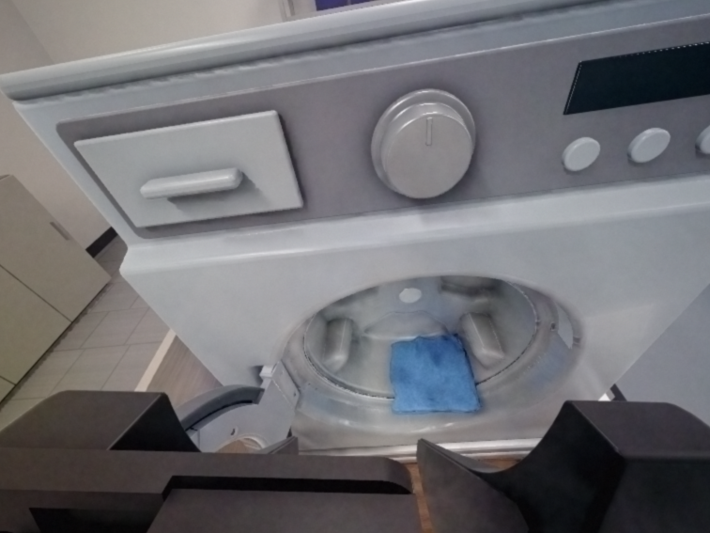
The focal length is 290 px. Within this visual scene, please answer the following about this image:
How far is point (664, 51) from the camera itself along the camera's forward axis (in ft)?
0.386

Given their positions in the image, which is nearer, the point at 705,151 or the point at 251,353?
the point at 705,151

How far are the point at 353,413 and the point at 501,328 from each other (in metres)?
0.206

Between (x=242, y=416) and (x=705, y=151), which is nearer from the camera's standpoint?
(x=705, y=151)

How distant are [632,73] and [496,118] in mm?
55

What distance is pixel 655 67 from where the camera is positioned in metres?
0.121

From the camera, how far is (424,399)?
347mm

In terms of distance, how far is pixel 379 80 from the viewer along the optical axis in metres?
0.125

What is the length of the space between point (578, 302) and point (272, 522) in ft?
0.766

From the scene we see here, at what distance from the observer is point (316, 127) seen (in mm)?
138

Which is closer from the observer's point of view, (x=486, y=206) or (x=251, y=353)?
(x=486, y=206)

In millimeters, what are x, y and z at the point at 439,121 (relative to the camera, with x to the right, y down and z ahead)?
(34, -59, 119)

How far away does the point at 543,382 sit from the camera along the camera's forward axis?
11.49 inches

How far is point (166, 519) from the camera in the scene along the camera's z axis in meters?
0.032

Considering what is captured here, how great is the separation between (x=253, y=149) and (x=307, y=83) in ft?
0.130

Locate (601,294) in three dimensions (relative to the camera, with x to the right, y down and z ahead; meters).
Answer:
(0.165, 0.019, 0.194)

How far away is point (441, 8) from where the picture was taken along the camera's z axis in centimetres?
11.0
